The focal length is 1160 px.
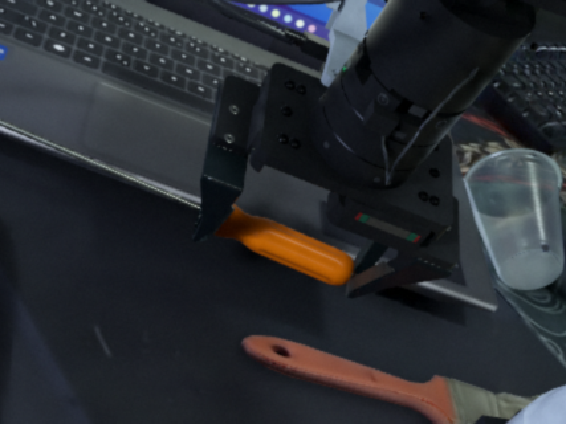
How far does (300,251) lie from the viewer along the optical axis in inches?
24.56

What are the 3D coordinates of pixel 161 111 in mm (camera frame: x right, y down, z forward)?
(-75, -62, 718)

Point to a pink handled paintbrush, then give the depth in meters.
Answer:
(339, 372), 0.621 meters

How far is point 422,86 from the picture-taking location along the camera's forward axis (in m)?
0.495

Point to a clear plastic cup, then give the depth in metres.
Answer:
[508,180], 0.805 metres

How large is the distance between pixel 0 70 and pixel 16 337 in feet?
0.642

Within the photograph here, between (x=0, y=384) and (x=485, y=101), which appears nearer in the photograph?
(x=0, y=384)

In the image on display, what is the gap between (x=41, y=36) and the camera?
28.62 inches

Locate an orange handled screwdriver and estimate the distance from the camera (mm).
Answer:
[280, 251], 622 mm

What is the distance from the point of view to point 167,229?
2.189 feet

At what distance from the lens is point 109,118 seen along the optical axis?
68.5 centimetres

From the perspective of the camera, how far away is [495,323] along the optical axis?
752 millimetres

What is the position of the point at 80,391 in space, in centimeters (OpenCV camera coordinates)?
(-9.4, 8.3, 53.5)

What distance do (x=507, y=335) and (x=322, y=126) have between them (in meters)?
0.272

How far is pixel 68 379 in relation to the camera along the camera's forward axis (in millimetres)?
538

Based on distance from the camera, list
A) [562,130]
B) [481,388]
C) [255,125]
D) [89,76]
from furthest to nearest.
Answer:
[562,130]
[89,76]
[481,388]
[255,125]

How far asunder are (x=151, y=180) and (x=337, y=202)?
5.69 inches

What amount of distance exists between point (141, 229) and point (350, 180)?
0.533ft

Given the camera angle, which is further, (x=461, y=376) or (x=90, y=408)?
(x=461, y=376)

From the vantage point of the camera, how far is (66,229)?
0.625 metres
